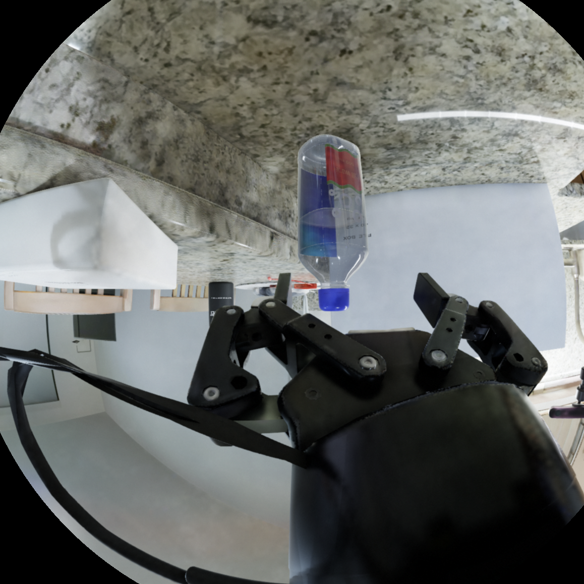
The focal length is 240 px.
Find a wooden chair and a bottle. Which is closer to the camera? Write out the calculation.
Wooden chair: at (56, 302), depth ≈ 40.1 cm
Bottle: at (326, 164), depth ≈ 20.9 cm
Comparison: 20.9 < 40.1
Closer to the camera: bottle
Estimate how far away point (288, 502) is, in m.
1.123
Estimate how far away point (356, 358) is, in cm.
7.4
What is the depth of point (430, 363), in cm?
7.0
